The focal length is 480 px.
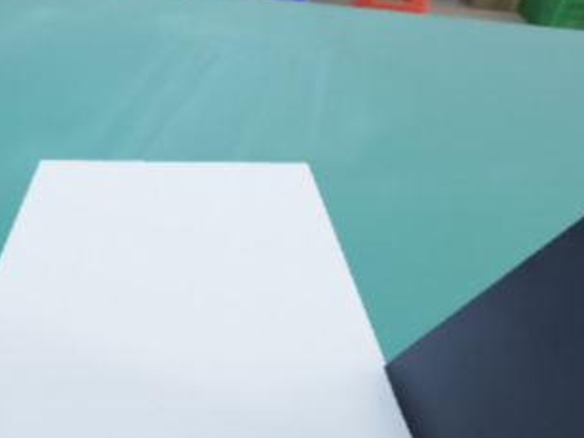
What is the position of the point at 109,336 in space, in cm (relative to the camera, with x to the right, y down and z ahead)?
(-3.2, 2.0, 8.2)

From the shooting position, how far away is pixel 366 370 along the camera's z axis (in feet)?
0.29

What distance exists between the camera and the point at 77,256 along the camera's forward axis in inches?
3.64

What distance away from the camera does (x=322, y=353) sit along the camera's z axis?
0.292 ft

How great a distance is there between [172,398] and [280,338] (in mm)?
21

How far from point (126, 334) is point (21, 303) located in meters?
0.02

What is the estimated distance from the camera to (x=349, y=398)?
8.4cm

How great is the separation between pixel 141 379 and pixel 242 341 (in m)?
0.02

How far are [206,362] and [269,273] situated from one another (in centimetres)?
2.3

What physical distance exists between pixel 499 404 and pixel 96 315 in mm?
60

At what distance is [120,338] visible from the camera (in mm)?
82

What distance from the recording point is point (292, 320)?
9.2cm

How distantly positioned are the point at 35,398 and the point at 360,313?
0.06 m

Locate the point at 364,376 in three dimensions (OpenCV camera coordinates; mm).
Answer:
(9, 24, 88)

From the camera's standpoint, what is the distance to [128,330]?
0.274 ft

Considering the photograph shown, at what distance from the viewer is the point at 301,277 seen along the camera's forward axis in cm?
10.0

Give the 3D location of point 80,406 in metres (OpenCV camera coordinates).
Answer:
(-0.033, 0.028, 0.073)

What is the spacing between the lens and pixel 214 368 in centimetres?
8.2
